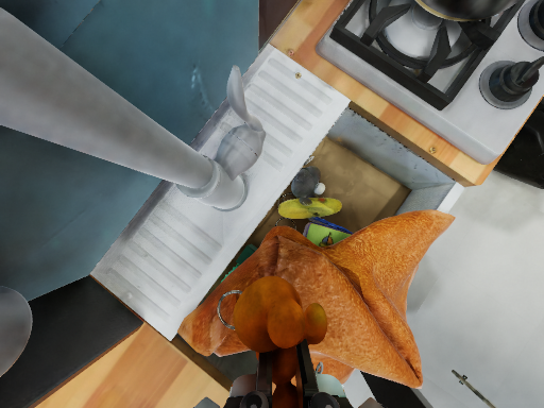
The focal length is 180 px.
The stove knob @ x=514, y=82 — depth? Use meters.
0.170

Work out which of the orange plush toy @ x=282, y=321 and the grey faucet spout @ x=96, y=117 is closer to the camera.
grey faucet spout

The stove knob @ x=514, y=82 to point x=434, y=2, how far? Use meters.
0.105

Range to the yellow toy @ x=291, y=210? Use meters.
0.245

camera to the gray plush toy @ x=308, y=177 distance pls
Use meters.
0.246

